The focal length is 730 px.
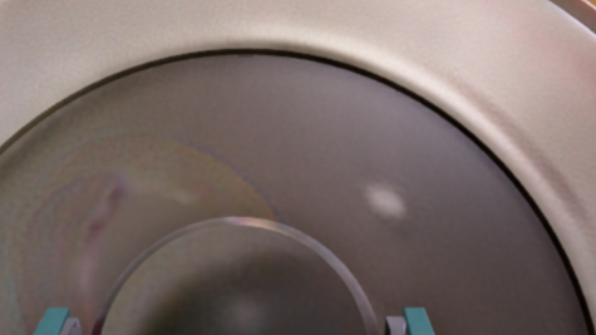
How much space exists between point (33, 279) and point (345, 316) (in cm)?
7.8

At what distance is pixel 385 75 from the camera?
18.6 cm

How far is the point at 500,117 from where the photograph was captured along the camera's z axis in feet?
0.607

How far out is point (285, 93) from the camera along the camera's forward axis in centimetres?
18.3

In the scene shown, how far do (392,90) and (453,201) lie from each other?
32mm

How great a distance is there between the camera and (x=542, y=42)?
0.207 m

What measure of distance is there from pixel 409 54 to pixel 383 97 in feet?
0.049

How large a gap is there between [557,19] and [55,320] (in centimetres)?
16.2

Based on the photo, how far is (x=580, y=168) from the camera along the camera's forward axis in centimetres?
18.5

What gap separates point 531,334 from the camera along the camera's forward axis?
16.7 centimetres

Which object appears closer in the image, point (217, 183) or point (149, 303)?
point (149, 303)

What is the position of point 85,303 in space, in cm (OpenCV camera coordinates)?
(-4.7, 3.0, 16.2)

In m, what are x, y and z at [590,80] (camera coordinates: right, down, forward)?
(0.081, -0.024, 0.203)

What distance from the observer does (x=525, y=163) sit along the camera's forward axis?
0.590 ft

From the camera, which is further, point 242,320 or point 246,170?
point 246,170

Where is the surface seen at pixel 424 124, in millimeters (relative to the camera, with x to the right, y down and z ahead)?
(32, -11, 183)

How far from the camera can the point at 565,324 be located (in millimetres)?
169

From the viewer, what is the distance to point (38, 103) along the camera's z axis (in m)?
0.180

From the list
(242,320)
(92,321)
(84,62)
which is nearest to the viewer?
(242,320)

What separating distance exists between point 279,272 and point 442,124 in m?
0.073

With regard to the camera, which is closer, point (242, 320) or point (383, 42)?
point (242, 320)

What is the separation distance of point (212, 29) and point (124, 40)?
2.3 centimetres

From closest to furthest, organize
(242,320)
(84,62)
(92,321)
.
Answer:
1. (242,320)
2. (92,321)
3. (84,62)
